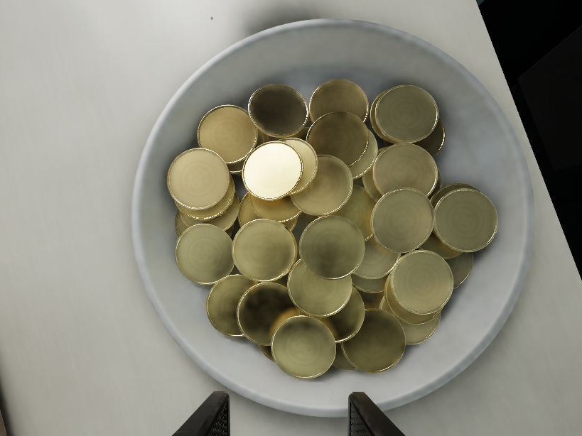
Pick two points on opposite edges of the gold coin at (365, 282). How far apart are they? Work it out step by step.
Physical size ≈ 1.8 cm
Opposite edges: (351, 283), (385, 282)
Apparent size = √((385 - 351)² + (283 - 282)²) = 34 px
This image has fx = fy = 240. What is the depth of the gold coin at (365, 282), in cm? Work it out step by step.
Distance = focal length · physical size / apparent size = 240 · 1.8 / 34 = 12.7 cm
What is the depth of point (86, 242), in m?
0.143
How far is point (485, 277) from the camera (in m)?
0.128
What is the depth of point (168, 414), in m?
0.137
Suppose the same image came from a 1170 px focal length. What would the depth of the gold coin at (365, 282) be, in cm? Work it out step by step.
Distance = focal length · physical size / apparent size = 1170 · 1.8 / 34 = 61.9 cm
